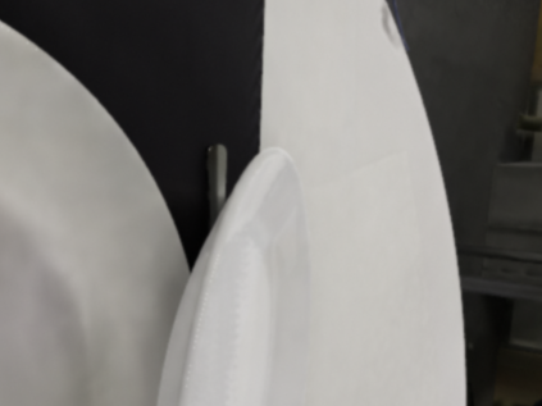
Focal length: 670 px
<question>Say whether the surface at [215, 22] sits closer to the lens than the surface at [274, 279] does.
1. Yes
2. No</question>
<answer>1</answer>
<question>How far is the small white plate at [245, 255] from me, looking through this camera?
1. 47.8 centimetres
2. 26.6 centimetres</question>
<answer>2</answer>
<question>From the camera's viewpoint, is the surface at [227, 249] closer in than the surface at [401, 200]?
1. No
2. Yes</question>
<answer>2</answer>
<question>How much more remote from the camera is the surface at [353, 131] than the surface at [240, 355]?
1. 11.3 centimetres
2. 22.8 centimetres</question>
<answer>1</answer>
<question>Can you estimate how far the surface at [240, 355] is from the small white plate at [245, 255]?
1. 4.2 centimetres
2. 1.0 centimetres
3. 2.1 centimetres
4. 8.5 centimetres</question>
<answer>1</answer>
